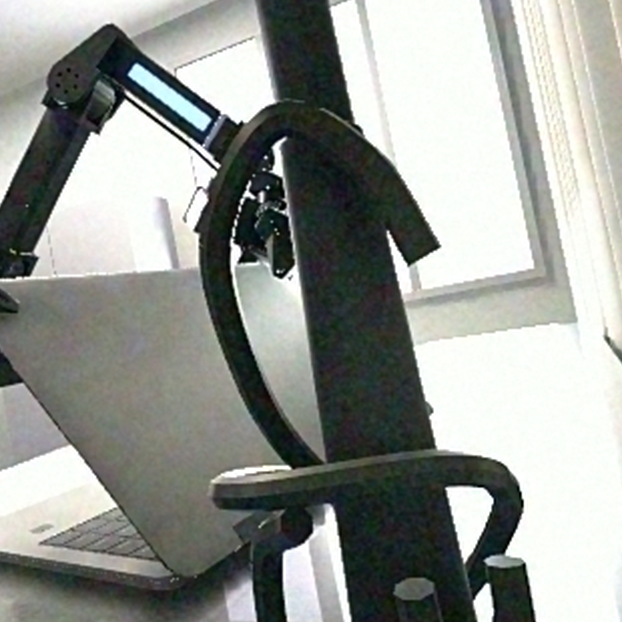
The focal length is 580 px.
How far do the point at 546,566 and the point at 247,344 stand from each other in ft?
0.664

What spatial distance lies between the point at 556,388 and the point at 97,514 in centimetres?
41.4

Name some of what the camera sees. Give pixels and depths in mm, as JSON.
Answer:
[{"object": "desk lamp cord", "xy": [231, 324], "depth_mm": 72}]

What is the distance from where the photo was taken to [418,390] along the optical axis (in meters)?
0.071

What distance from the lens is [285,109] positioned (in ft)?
0.200

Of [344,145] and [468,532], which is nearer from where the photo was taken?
[344,145]

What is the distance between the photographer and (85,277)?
38.6cm

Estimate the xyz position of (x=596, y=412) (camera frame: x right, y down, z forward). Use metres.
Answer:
(0.207, 0.074, 0.444)

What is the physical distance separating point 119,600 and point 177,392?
0.372 feet

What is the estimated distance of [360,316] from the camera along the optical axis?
0.224 ft

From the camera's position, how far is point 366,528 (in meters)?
0.068

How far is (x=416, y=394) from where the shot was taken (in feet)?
0.231

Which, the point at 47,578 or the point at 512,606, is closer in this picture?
the point at 512,606

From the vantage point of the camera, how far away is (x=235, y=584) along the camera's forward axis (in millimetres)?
254

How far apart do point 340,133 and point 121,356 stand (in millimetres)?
301

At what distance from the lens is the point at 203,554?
25.2 cm

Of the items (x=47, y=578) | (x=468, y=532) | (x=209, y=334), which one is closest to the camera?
(x=468, y=532)

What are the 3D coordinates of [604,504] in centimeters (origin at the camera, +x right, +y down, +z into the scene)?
(13.2, 8.7, 27.6)
